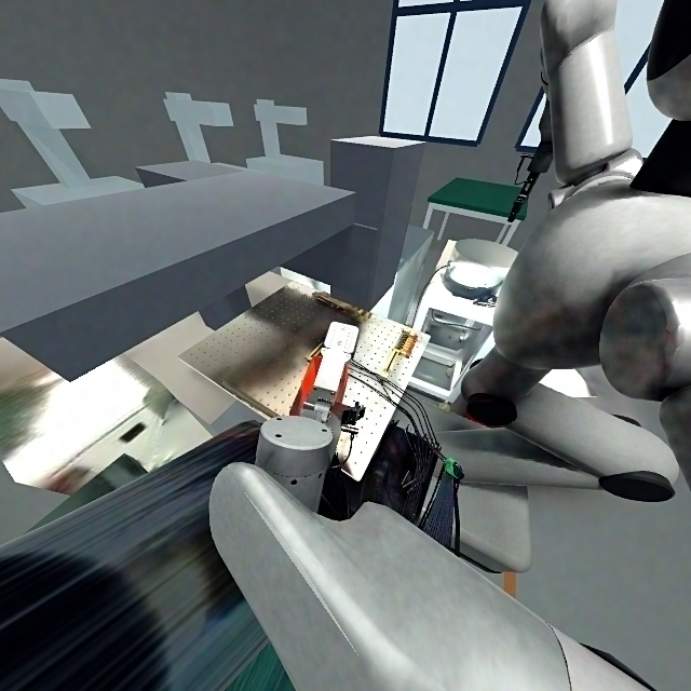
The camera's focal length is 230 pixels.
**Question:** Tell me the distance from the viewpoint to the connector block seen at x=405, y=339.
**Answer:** 72.4 cm

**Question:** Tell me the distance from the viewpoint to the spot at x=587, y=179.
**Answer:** 42.3 cm

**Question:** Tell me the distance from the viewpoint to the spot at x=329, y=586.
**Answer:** 10.2 cm

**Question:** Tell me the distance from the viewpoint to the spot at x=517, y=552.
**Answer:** 73.5 cm

